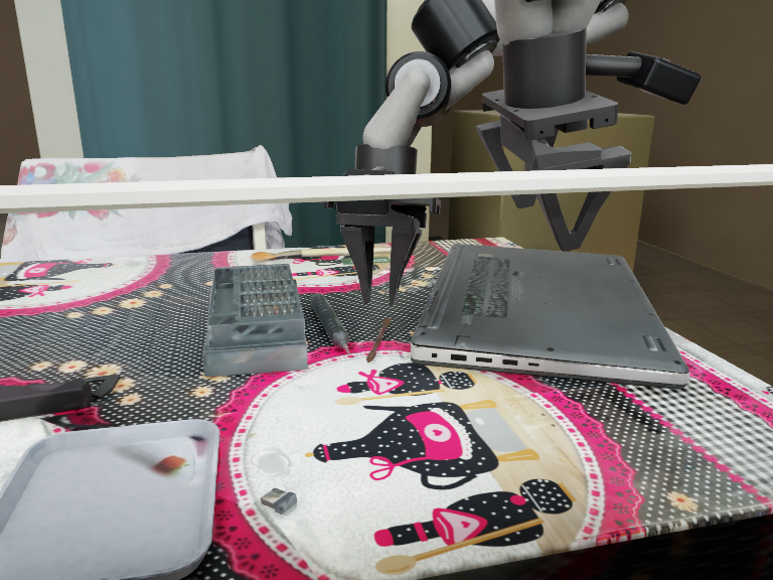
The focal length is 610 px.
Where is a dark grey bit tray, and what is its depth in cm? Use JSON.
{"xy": [275, 322], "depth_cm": 53.1}
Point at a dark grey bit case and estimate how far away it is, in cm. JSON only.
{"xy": [285, 353], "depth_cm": 53.3}
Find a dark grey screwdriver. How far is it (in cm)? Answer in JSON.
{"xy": [329, 319], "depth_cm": 61.3}
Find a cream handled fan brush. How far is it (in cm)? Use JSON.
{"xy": [265, 256], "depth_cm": 87.5}
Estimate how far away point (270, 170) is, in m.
1.038
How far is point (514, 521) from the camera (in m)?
0.356
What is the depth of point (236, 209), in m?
1.023
